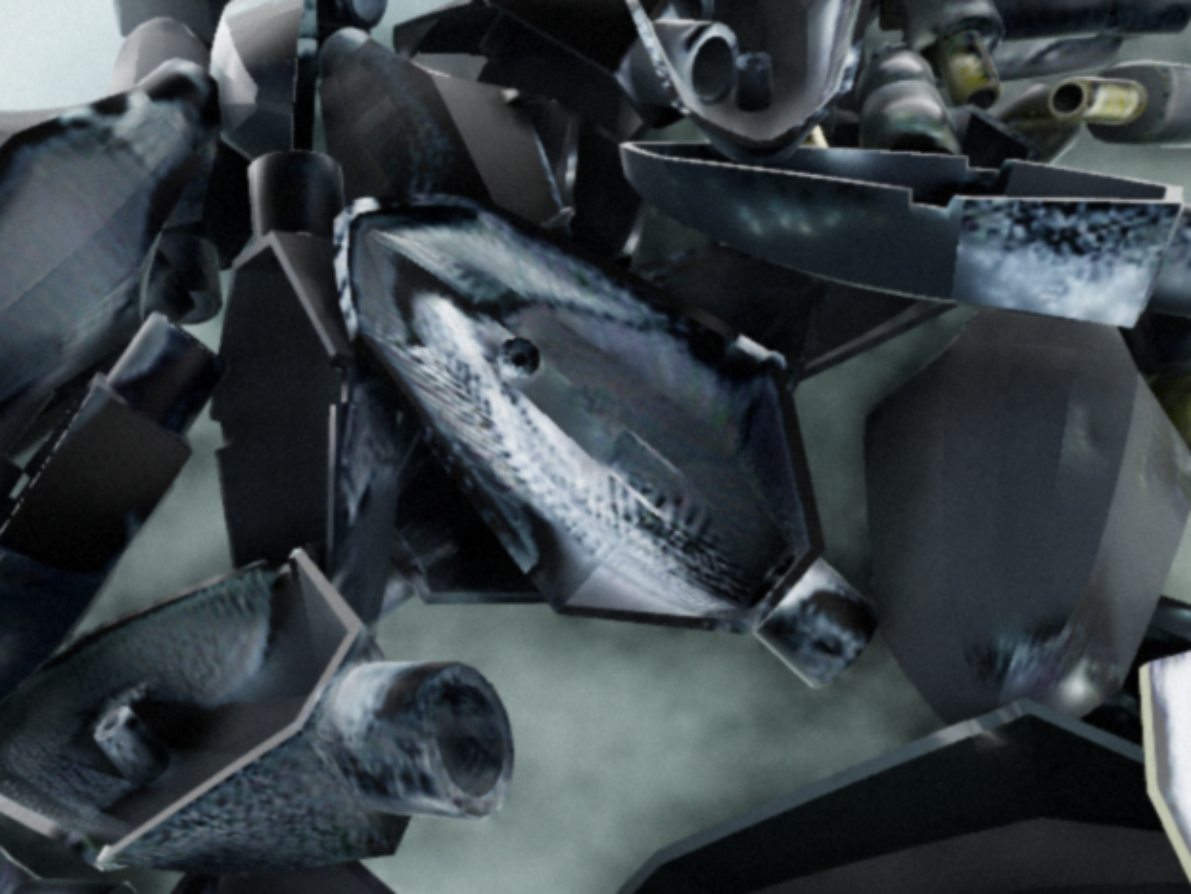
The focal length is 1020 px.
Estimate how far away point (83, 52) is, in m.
0.299
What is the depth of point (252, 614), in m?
0.150
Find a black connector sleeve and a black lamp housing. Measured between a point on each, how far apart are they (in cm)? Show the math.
Black connector sleeve: at (1142, 104), depth ≈ 18.8 cm
Black lamp housing: at (277, 20), depth ≈ 16.6 cm
Difference across the image ≈ 15.5 cm
Depth difference = 18.8 − 16.6 = 2.2 cm
Distance = √(difference across the image² + depth difference²) = √(15.5² + 2.2²) = 15.7 cm
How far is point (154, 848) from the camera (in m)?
0.115
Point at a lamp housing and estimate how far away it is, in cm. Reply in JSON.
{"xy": [169, 768], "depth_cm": 15.2}
